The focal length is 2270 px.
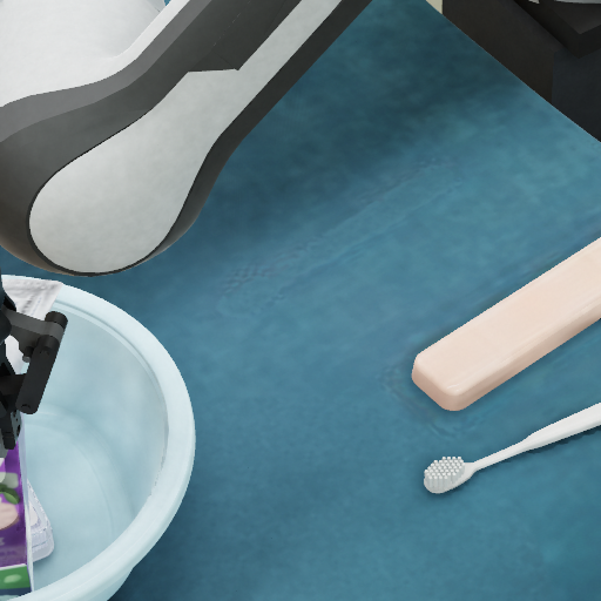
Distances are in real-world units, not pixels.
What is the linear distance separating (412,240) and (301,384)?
143mm

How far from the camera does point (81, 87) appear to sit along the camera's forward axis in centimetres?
95.0

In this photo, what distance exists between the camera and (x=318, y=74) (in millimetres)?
1605

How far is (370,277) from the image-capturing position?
4.820ft

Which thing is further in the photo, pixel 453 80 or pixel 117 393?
pixel 453 80

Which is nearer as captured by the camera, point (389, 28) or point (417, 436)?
point (417, 436)

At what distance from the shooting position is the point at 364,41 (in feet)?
5.337

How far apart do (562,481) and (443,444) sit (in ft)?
0.251

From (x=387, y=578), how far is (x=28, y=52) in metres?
0.456

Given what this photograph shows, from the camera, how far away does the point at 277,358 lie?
142.5 centimetres

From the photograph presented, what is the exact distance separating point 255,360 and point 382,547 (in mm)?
166

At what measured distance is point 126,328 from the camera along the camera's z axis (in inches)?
52.43

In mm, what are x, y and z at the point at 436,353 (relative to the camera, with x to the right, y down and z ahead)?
(84, 33, 1401)

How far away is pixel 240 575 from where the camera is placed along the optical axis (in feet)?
4.307

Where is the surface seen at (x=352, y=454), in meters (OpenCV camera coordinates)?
(0.032, 0.093, 1.370)

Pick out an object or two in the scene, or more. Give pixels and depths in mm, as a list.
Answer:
- white toothbrush [436,479]: 1338 mm
- pink toothbrush case [539,302]: 1427 mm

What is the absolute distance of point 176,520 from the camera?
1342 millimetres
